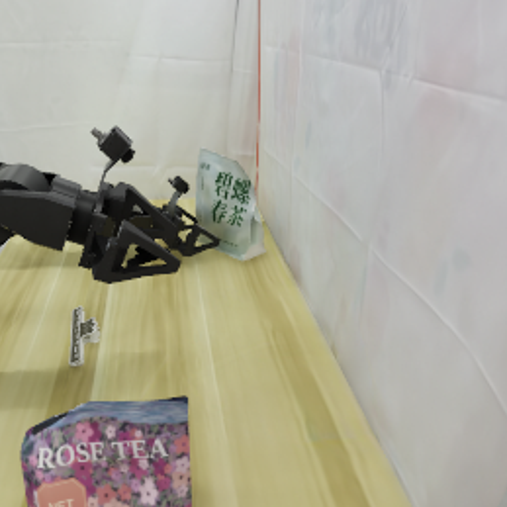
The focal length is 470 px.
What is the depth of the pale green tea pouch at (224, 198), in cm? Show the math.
Actual span ≈ 21.8 cm
Opposite edges: (214, 152), (237, 258)
Span in pixels = √((237 − 214)² + (258 − 152)²) = 108 px
Distance = focal length × actual span / span in pixels = 470 × 21.8 / 108 = 94.9 cm
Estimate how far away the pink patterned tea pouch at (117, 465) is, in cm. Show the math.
Actual span ≈ 15.8 cm
Opposite edges: (21, 470), (189, 462)
Span in pixels = √((189 − 21)² + (470 − 462)²) = 168 px
Distance = focal length × actual span / span in pixels = 470 × 15.8 / 168 = 44.2 cm
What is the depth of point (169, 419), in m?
0.444
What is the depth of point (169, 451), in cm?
45.1
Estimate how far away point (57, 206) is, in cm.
47.0
